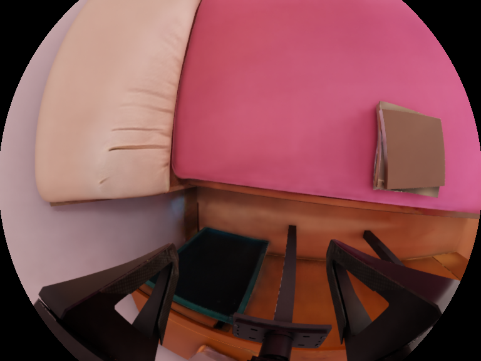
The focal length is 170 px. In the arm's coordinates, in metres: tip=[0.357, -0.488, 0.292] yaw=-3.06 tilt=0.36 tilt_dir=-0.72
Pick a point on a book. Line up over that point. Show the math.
Book: at (377, 148)
Going straight down, the gripper lands at: (284, 185)
Offset right in the picture: about 0.244 m
Offset up in the picture: about 0.093 m
Picture right, in the arm's axes = (cos(yaw), sin(yaw)) = (cos(-3.06), sin(-3.06)) = (-0.997, -0.082)
Picture up, in the arm's axes = (-sin(yaw), cos(yaw)) = (0.082, -0.997)
Move = offset right * picture right + offset up * picture up = 0.244 * (-0.997, -0.082) + 0.093 * (0.082, -0.997) = (-0.236, -0.113) m
New position = tip + move = (0.357, -0.488) + (-0.236, -0.113) = (0.121, -0.601) m
Length of the move = sqrt((-0.236)^2 + (-0.113)^2) = 0.262 m
Lined up to begin with (within 0.02 m)? 0.262 >= 0.02, so no
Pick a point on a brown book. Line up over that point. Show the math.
Brown book: at (409, 158)
Going straight down, the gripper lands at: (284, 185)
Offset right in the picture: about 0.325 m
Offset up in the picture: about 0.069 m
Picture right, in the arm's axes = (cos(yaw), sin(yaw)) = (cos(-3.06), sin(-3.06)) = (-0.997, -0.082)
Picture up, in the arm's axes = (-sin(yaw), cos(yaw)) = (0.082, -0.997)
Move = offset right * picture right + offset up * picture up = 0.325 * (-0.997, -0.082) + 0.069 * (0.082, -0.997) = (-0.318, -0.095) m
New position = tip + move = (0.357, -0.488) + (-0.318, -0.095) = (0.039, -0.583) m
Length of the move = sqrt((-0.318)^2 + (-0.095)^2) = 0.332 m
Lined up to begin with (within 0.02 m)? 0.332 >= 0.02, so no
